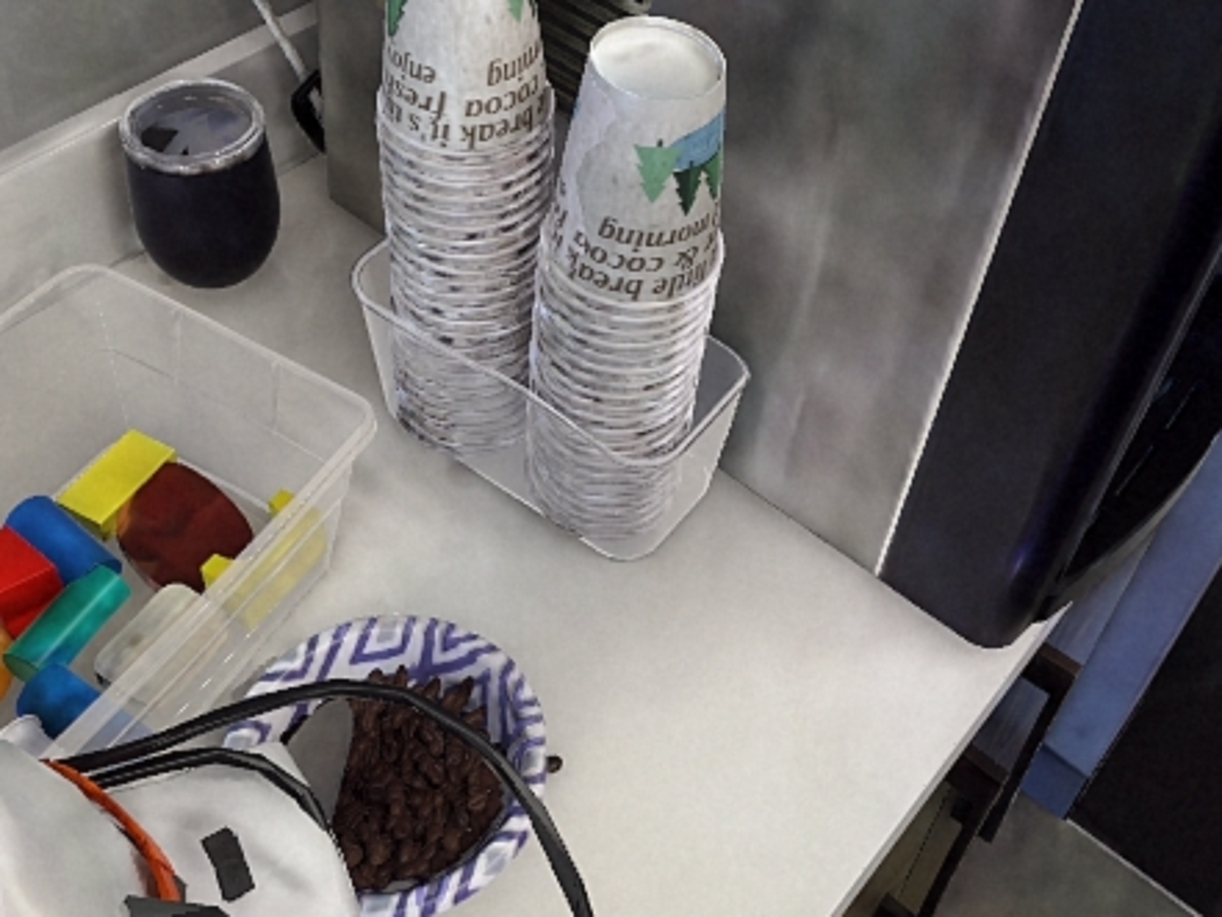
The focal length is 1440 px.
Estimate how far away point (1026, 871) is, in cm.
158.9
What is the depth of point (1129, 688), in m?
1.45
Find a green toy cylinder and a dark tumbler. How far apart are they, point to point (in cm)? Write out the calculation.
Green toy cylinder: pixel (37, 652), depth ≈ 69.3 cm
Dark tumbler: pixel (198, 223), depth ≈ 85.7 cm
Gap across the image ≈ 21.4 cm
Depth gap = 85.7 - 69.3 = 16.4 cm
Total distance = √(gap across the image² + depth gap²) = √(21.4² + 16.4²) = 27.0 cm
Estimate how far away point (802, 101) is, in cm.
66.6
